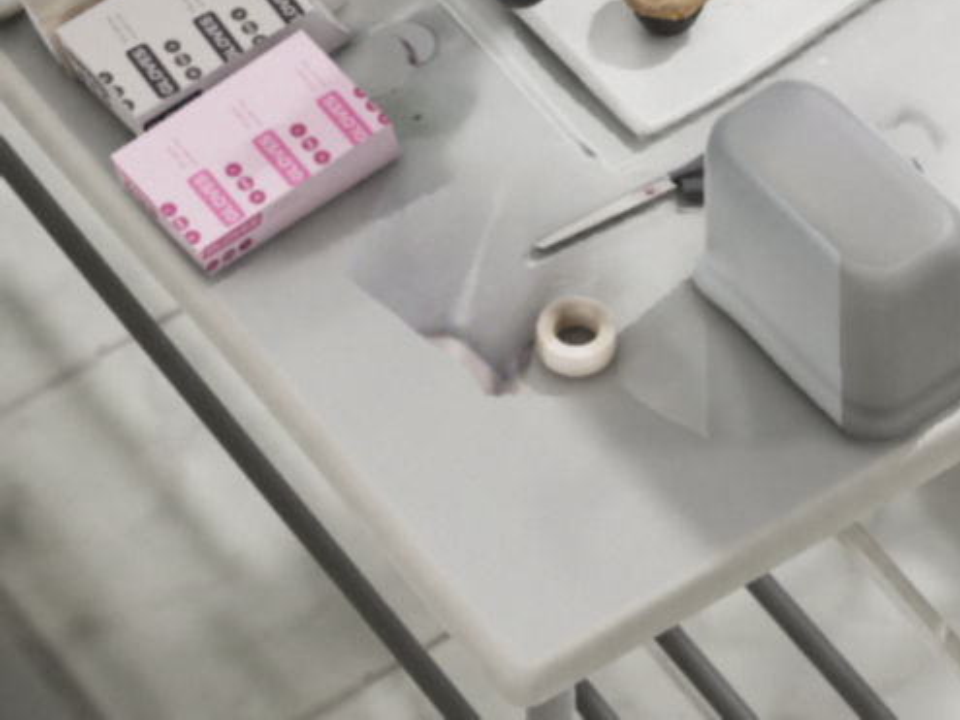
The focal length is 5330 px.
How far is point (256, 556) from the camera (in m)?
5.173
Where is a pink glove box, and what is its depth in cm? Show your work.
Location: (235, 167)
Endpoints: (157, 219), (357, 87)
Span in pixels = sqrt((357 - 157)^2 + (219 - 87)^2) = 240 px
Actual span: about 19.5 cm
Depth = focal length * actual span / span in pixels = 5330 * 19.5 / 240 = 433.1 cm
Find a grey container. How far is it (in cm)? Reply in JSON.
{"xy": [867, 321], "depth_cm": 404.6}
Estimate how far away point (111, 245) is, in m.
5.408
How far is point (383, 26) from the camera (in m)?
4.395
